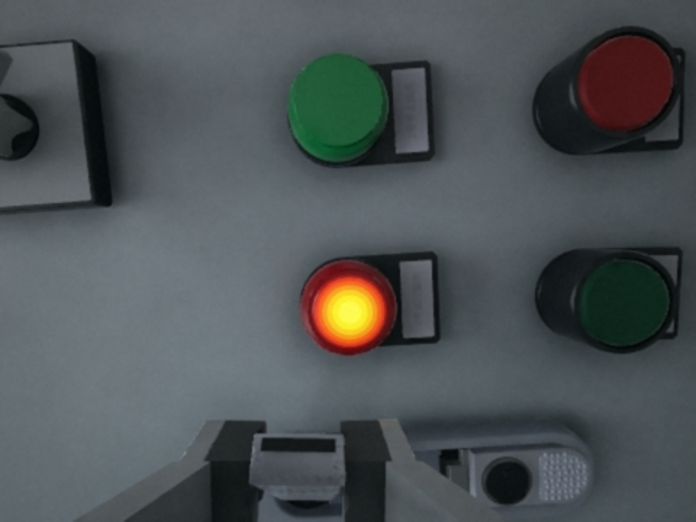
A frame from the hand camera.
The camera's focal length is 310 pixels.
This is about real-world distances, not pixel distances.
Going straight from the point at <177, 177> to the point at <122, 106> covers 29mm.
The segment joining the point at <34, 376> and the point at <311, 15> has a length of 157mm.
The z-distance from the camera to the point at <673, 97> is 95mm.
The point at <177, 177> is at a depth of 98mm.
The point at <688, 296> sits 118mm from the camera.
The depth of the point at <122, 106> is 95mm.
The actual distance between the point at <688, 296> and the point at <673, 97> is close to 67mm.
